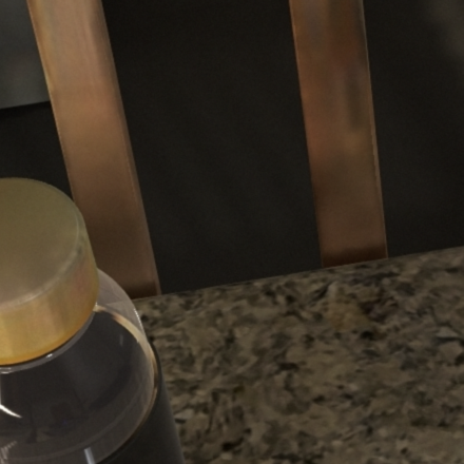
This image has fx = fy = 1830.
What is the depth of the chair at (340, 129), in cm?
96.7
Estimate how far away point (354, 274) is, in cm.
76.6
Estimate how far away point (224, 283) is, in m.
2.12
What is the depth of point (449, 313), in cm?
74.5
